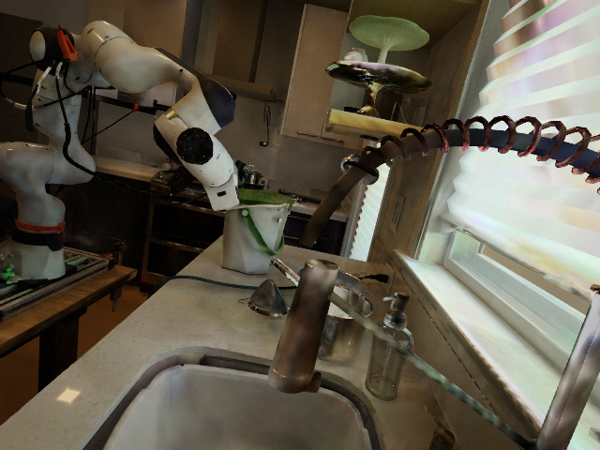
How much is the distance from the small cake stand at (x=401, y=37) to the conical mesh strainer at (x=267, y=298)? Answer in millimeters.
roughly 802mm
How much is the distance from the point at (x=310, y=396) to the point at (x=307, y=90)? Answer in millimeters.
roughly 2449mm
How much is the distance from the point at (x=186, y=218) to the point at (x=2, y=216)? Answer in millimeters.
roughly 1498mm
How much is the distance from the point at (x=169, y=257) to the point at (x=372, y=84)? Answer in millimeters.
roughly 2080mm
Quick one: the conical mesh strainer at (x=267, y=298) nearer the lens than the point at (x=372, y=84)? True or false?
true
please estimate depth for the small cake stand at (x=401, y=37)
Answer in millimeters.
roughly 976mm
